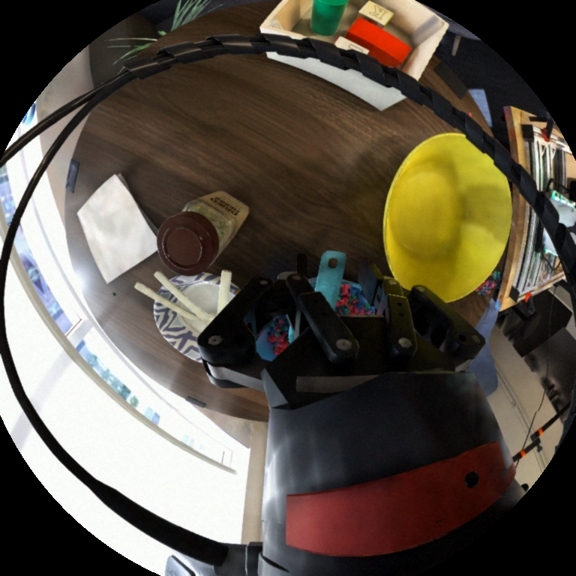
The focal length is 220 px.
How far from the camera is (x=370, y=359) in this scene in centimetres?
7.6

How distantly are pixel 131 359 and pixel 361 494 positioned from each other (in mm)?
516

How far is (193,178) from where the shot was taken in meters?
0.201

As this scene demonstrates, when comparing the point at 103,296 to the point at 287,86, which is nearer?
the point at 287,86

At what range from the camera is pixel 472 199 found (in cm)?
17.8

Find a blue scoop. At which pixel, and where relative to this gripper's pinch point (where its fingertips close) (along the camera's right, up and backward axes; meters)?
(327, 284), offset (-0.002, -0.014, -0.012)

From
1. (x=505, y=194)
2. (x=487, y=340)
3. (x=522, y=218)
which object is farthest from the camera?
(x=487, y=340)

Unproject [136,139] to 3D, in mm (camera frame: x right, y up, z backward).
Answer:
(-179, 175, -169)

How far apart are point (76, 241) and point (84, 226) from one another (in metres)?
0.065

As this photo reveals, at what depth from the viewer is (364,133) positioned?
17.3cm

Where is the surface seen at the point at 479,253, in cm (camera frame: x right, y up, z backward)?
(23.3, 4.2, -18.9)

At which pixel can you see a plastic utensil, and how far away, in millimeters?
(181, 309), 246 millimeters

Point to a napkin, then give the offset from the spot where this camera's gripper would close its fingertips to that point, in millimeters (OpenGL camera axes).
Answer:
(127,226), offset (-241, 61, -48)

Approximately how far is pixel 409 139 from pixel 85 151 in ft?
1.368

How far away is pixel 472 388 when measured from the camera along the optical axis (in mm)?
36

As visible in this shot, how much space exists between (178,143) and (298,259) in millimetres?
188

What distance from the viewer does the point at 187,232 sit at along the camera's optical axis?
0.126 m

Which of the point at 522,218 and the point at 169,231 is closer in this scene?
the point at 169,231

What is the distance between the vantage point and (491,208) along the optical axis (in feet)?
0.524

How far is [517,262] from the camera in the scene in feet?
1.223
